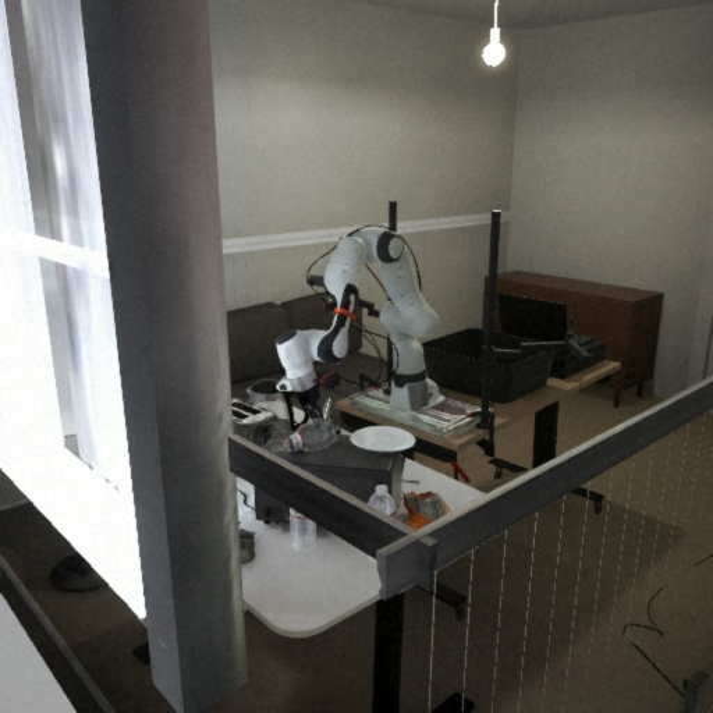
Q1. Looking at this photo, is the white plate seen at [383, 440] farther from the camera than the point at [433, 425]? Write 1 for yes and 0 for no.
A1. 0

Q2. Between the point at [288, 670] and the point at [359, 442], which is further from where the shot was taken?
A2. the point at [288, 670]

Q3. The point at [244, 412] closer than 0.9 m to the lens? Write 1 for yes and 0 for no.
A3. 0

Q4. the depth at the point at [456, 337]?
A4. 3.08 m

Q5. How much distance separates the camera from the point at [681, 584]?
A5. 2.83 m

